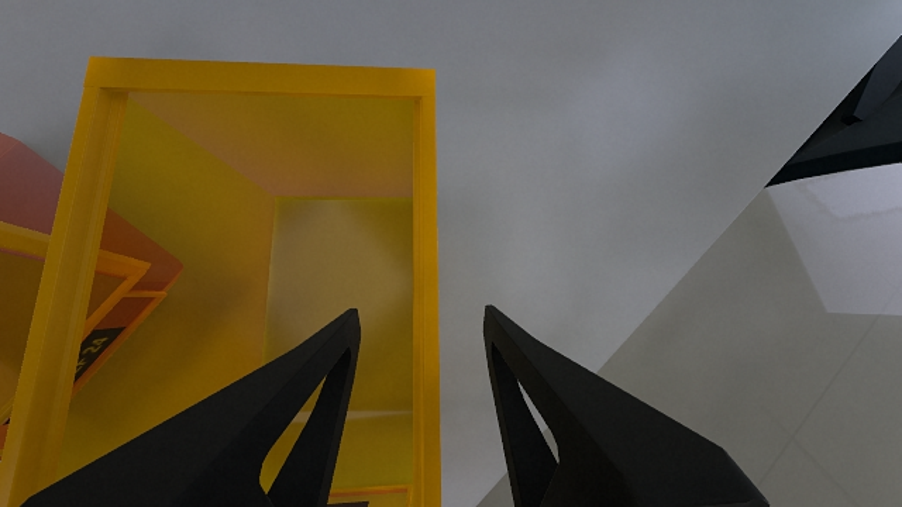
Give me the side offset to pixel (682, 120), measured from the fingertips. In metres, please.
Right: 0.268 m
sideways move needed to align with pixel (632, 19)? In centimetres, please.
Right: 23.2 cm
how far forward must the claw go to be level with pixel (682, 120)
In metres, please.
0.209 m
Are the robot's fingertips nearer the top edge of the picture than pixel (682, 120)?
No
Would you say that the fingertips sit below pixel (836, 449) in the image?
No
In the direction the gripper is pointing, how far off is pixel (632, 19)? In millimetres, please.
284 mm
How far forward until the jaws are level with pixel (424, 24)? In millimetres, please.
273 mm
